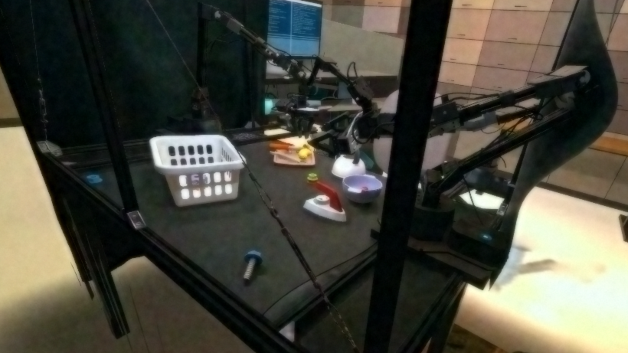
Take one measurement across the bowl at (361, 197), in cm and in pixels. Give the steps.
True size ~ 10.9 cm
Edge pixels: (343, 188), (381, 188)
Size in pixels = 381 - 343 = 38 px
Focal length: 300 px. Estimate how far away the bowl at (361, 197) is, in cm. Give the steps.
Distance = focal length * true size / size in pixels = 300 * 10.9 / 38 = 86.1 cm
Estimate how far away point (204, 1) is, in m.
1.14
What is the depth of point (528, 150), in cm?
69.8
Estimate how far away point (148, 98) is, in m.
1.14
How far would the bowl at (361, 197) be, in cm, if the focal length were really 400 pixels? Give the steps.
Distance = focal length * true size / size in pixels = 400 * 10.9 / 38 = 114.7 cm
